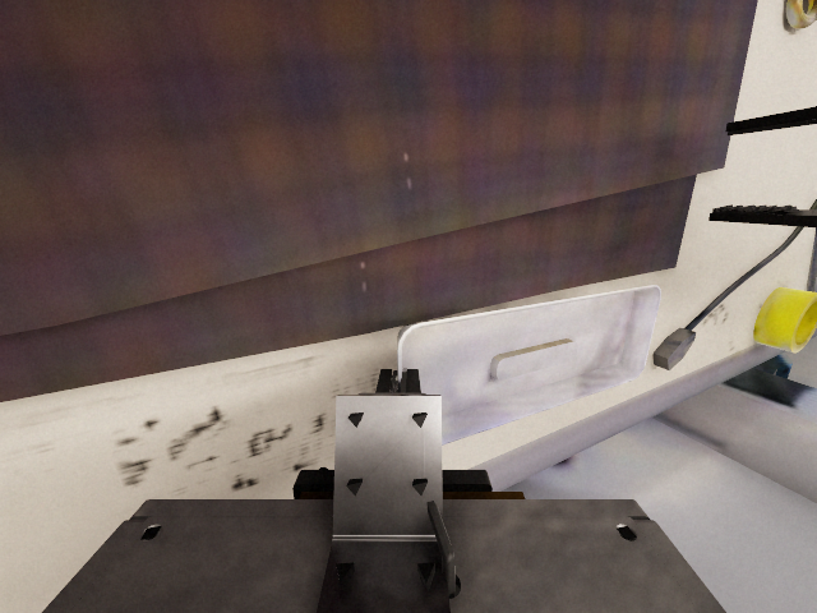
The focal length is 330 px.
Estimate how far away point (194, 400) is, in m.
0.208
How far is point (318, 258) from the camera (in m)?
0.211
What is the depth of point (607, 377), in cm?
27.4
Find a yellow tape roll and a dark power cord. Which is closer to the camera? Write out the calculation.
Yellow tape roll: at (787, 332), depth ≈ 52.3 cm
Dark power cord: at (679, 345), depth ≈ 42.4 cm
Comparison: 42.4 < 52.3
Closer: dark power cord
